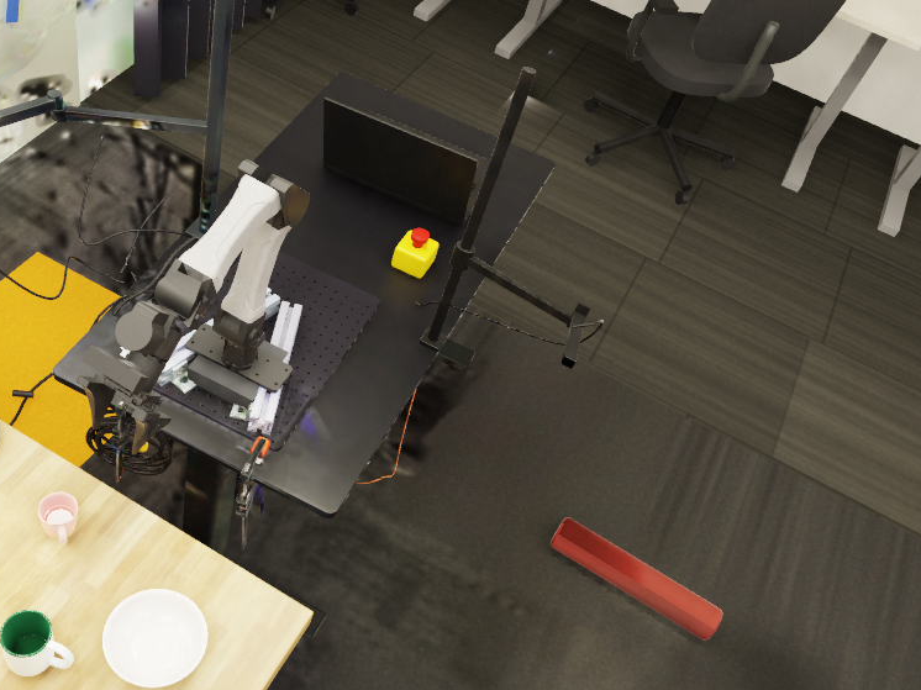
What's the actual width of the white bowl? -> About 16 centimetres
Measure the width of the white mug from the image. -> About 8 centimetres
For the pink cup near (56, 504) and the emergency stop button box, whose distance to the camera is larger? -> The emergency stop button box
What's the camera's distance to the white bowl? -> About 151 centimetres
